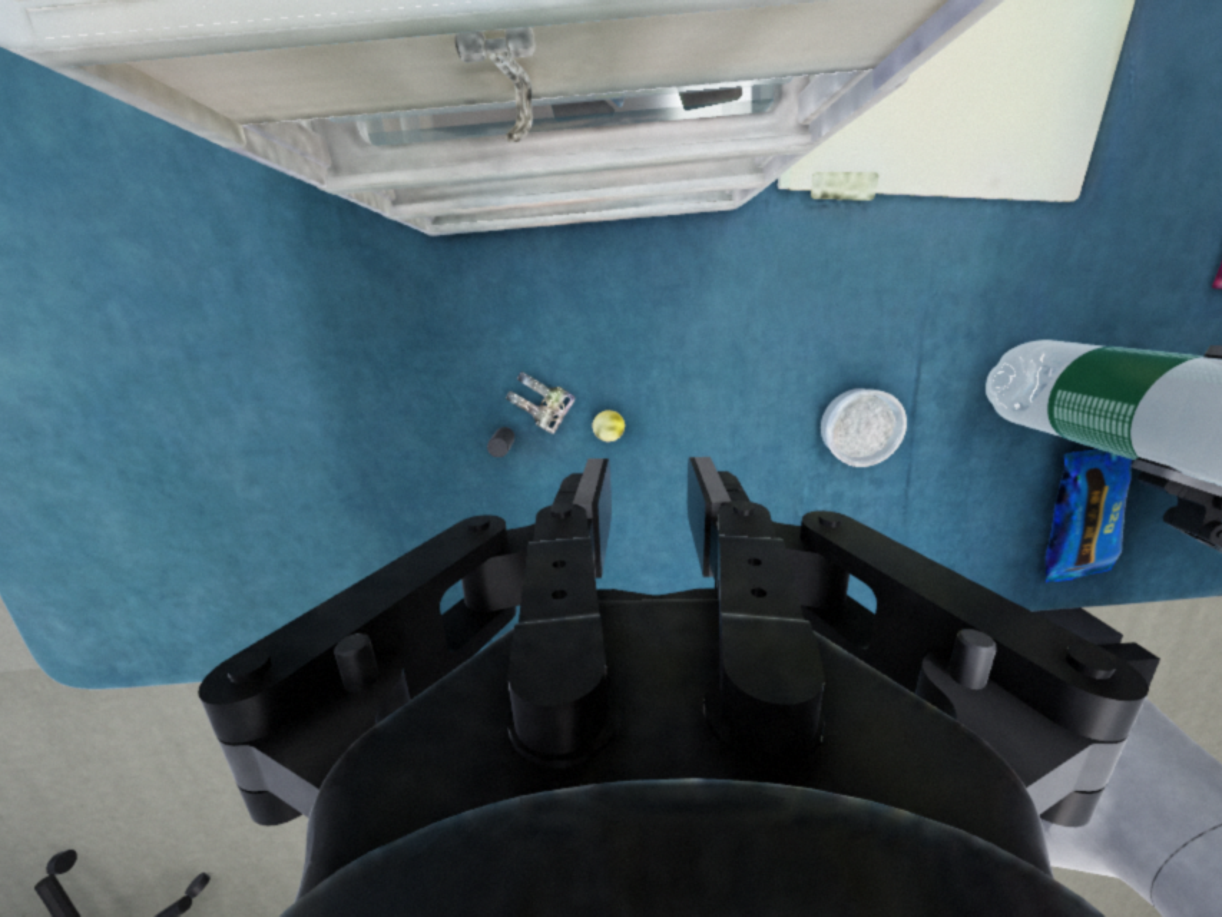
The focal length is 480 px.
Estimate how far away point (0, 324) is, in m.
0.320
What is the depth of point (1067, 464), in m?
0.395
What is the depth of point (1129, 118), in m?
0.324
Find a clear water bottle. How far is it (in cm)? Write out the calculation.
Position in the image: (1191, 416)
Opposite edges: (1172, 467), (1185, 353)
Span in the image = sqrt((1185 - 1172)**2 + (467 - 353)**2) = 115 px
Physical span ~ 6.3 cm
Depth = focal length * physical span / span in the image = 480 * 6.3 / 115 = 26.3 cm
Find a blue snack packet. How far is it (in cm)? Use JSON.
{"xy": [1093, 487], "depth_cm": 39.1}
